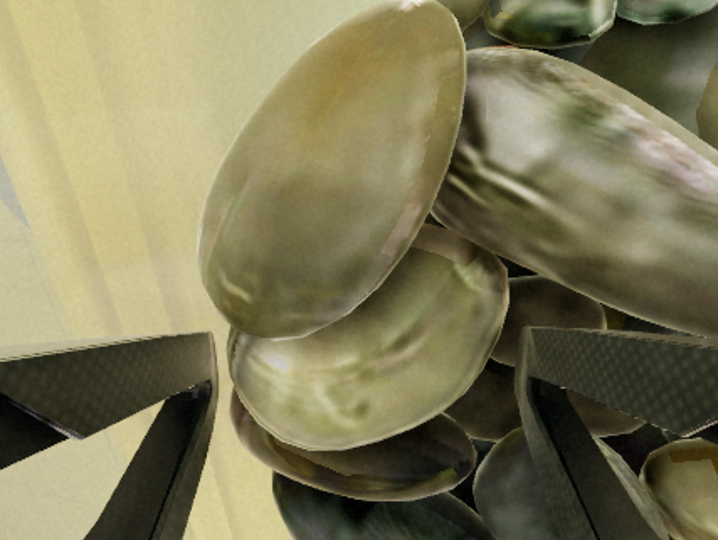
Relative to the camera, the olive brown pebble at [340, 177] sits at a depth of 7.1cm.
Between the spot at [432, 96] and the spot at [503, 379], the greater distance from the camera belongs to the spot at [503, 379].
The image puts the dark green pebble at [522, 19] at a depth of 8.4cm.
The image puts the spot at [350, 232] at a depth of 7.1cm.
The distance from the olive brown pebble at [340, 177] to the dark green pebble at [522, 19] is 4.5cm.
